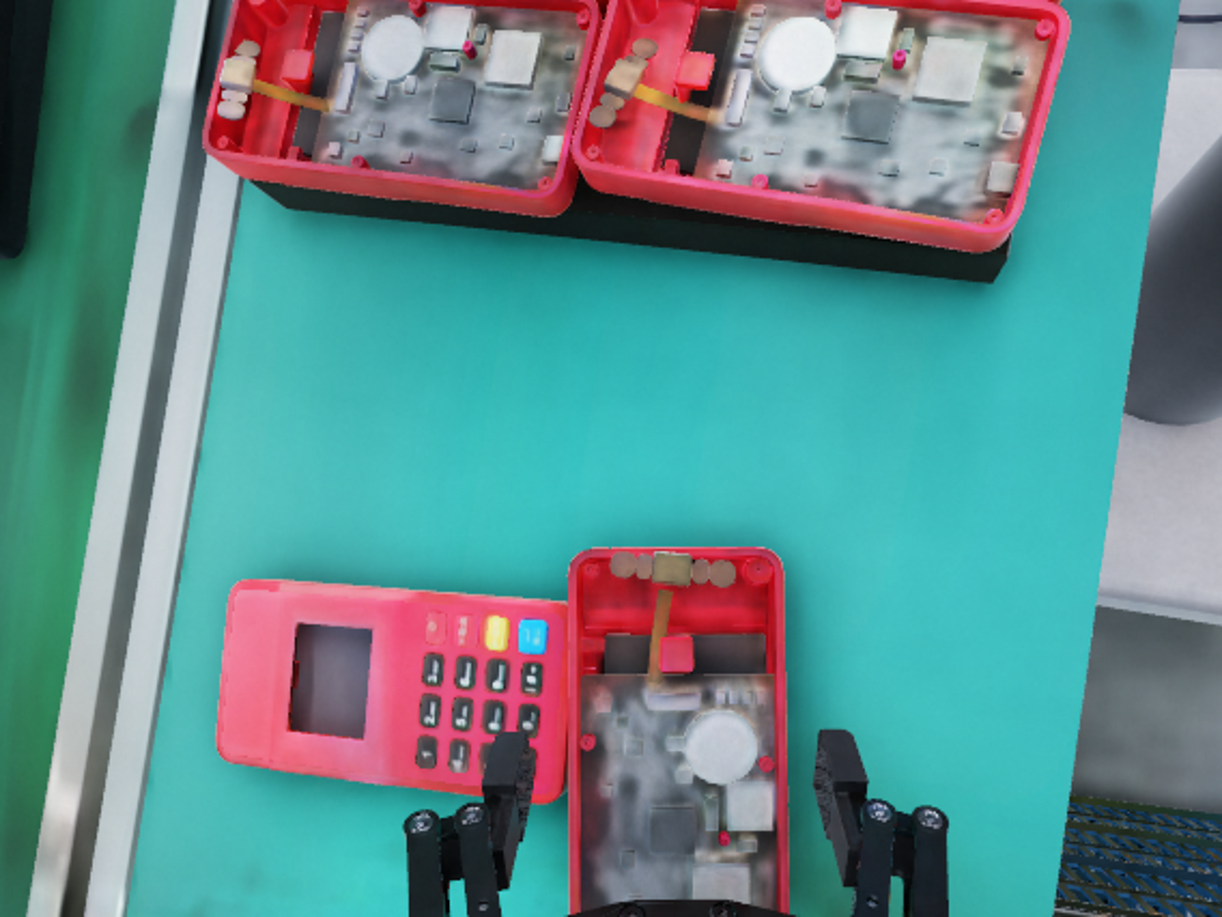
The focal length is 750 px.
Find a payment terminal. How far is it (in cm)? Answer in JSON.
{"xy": [676, 795], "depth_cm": 21.7}
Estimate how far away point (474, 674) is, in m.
0.233
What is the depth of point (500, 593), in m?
0.248
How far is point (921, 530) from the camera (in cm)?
22.2
